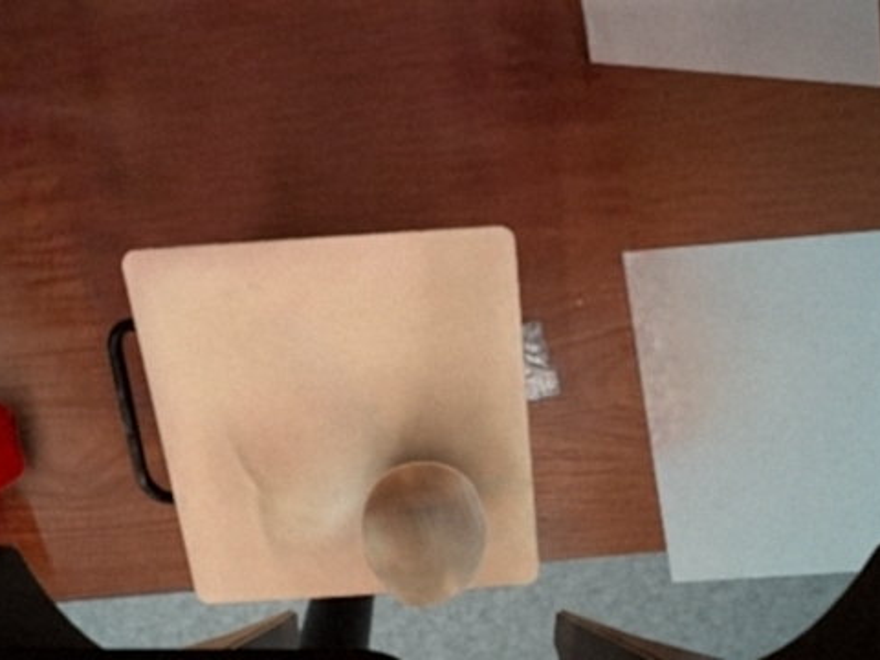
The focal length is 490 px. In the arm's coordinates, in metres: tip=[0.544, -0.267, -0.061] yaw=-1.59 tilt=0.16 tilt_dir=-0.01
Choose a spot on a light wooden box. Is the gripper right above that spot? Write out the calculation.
Light wooden box: pixel (275, 417)
Where the gripper would land: (424, 574)
Offset right in the picture ≈ -0.062 m
Offset up in the picture ≈ 0.037 m
Picture right, in the arm's axes = (cos(yaw), sin(yaw)) = (cos(-1.59), sin(-1.59)) = (-0.019, -1.000)
Picture up, in the arm's axes = (-sin(yaw), cos(yaw)) = (1.000, -0.019)
Move = offset right * picture right + offset up * picture up = -0.062 * (-0.019, -1.000) + 0.037 * (1.000, -0.019) = (0.038, 0.061) m
Target = tip + move = (0.544, -0.267) + (0.038, 0.061) = (0.582, -0.206) m
Length of the move = sqrt(0.038^2 + 0.061^2) = 0.072 m
Lined up (within 0.02 m)? 0.072 >= 0.02, so no
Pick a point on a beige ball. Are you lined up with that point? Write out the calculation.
Beige ball: pixel (420, 508)
Where the gripper would land: (424, 574)
Offset right in the picture ≈ -0.001 m
Offset up in the picture ≈ 0.019 m
Picture right, in the arm's axes = (cos(yaw), sin(yaw)) = (cos(-1.59), sin(-1.59)) = (-0.019, -1.000)
Picture up, in the arm's axes = (-sin(yaw), cos(yaw)) = (1.000, -0.019)
Move = offset right * picture right + offset up * picture up = -0.001 * (-0.019, -1.000) + 0.019 * (1.000, -0.019) = (0.019, 0.001) m
Target = tip + move = (0.544, -0.267) + (0.019, 0.001) = (0.563, -0.266) m
Length of the move = sqrt(0.019^2 + 0.001^2) = 0.019 m
Lined up (within 0.02 m)? 0.019 < 0.02, so yes
